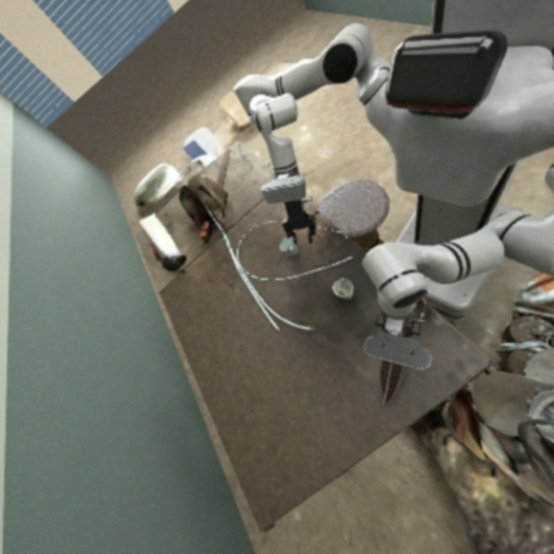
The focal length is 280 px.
Depth of the short metal cylinder seen at <526, 332> from the viewer, in cm? Reply in plain English.
Answer: Roughly 124.9 cm.
Tell me how far into the scene the brown cloth seen at <195, 211> sits, measured from the camera. Report lengths in cm. Reply in plain English.
Answer: That's 111.1 cm.
what depth is the spot at <35, 339> at
Report lengths in cm. Reply in plain English.
Answer: Somewhere near 103.4 cm.
Camera distance of the spot at <213, 221>, in cm? Reply in plain English.
Answer: 111.8 cm or so.
